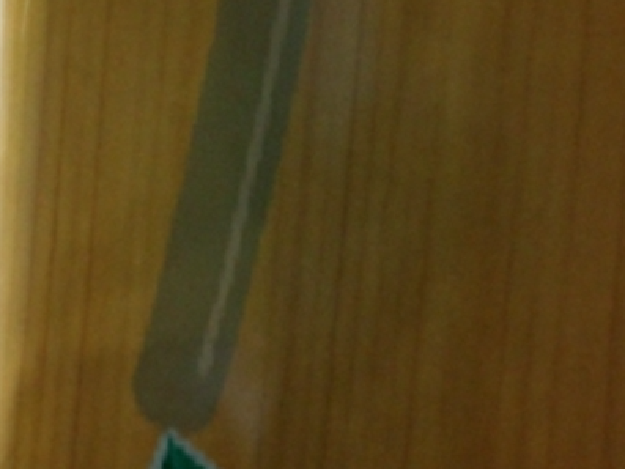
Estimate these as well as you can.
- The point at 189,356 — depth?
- 8.6 centimeters
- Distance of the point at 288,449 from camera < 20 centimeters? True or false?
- true
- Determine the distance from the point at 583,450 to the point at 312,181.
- 2.9 centimeters
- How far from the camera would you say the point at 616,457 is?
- 8.2 centimeters
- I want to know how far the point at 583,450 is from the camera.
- 8.2 centimeters
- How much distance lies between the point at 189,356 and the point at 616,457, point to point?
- 3.3 centimeters
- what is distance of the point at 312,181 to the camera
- 8.3 centimeters
